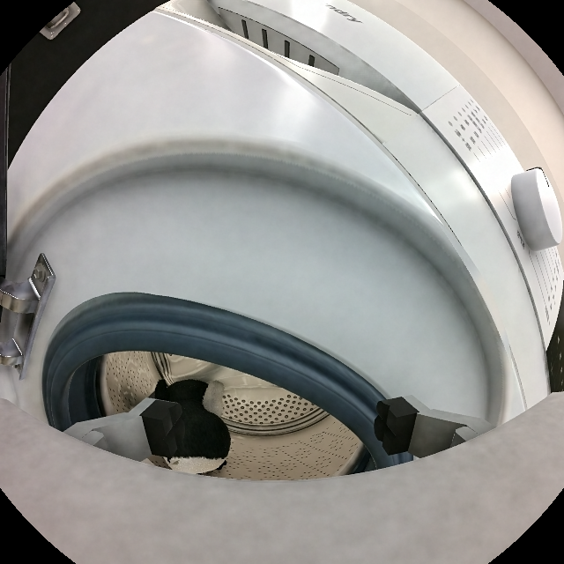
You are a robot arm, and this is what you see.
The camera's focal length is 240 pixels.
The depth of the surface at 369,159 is 8.6 centimeters.
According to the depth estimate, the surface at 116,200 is 10.3 centimeters from the camera.
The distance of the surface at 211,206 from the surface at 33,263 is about 15.0 centimeters.
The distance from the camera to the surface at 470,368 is 11.1 centimeters.
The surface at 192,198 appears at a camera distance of 10.3 centimeters.
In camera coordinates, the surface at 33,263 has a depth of 10.8 centimeters.
